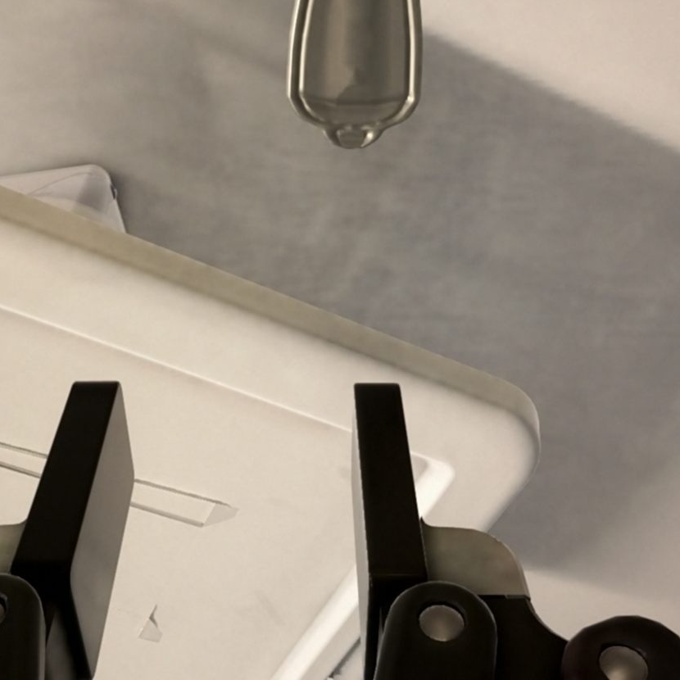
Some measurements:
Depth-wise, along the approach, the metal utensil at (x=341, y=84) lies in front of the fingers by 0.056m.
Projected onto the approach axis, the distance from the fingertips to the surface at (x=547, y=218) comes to 0.206m.
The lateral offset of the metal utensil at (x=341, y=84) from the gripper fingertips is 0.016m right.
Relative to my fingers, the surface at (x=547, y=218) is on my right.
